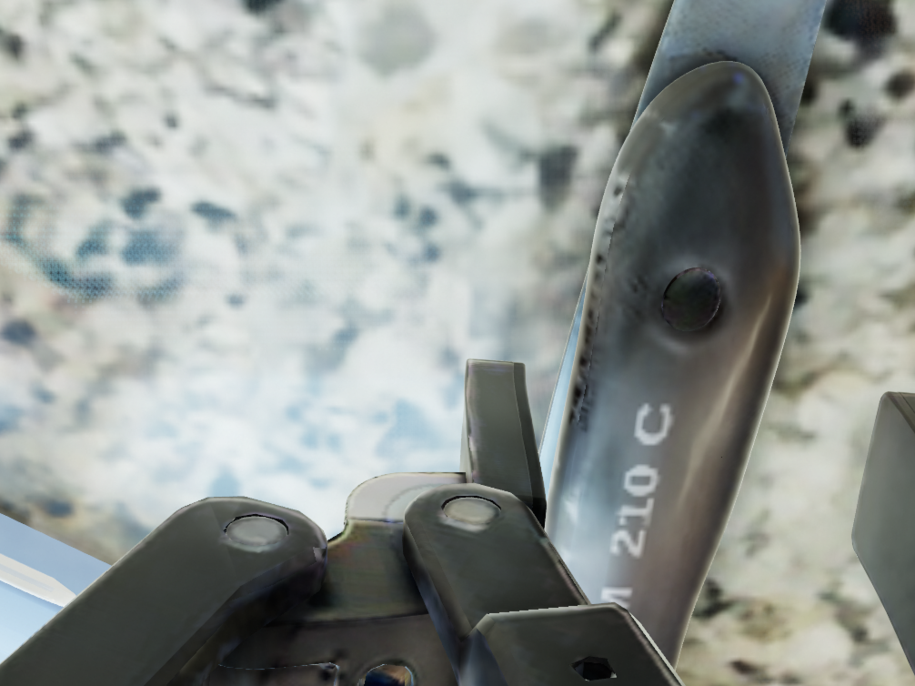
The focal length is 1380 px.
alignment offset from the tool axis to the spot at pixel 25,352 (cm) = left: 8.4, then up: 0.7
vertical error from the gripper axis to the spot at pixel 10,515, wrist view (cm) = down: 2.1
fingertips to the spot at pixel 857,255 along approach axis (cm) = 0.6
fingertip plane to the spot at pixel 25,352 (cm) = 1.1
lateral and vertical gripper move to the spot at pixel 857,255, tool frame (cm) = right: 1.9, then up: 2.3
